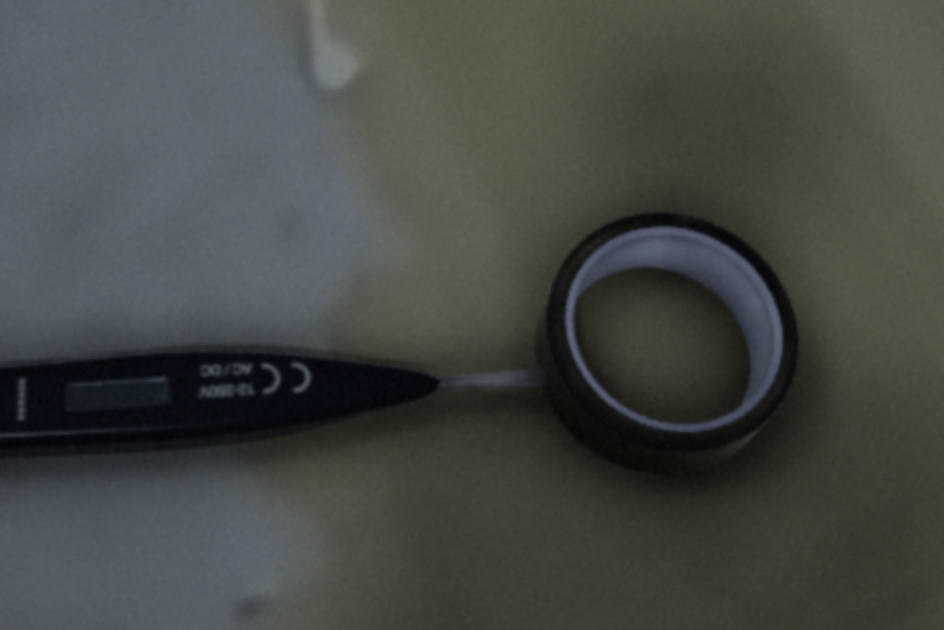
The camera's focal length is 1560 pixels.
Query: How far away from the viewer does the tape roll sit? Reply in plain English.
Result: The image puts the tape roll at a depth of 11.8 inches.
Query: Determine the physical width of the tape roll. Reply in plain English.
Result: Width-wise, the tape roll comes in at 2.1 inches.
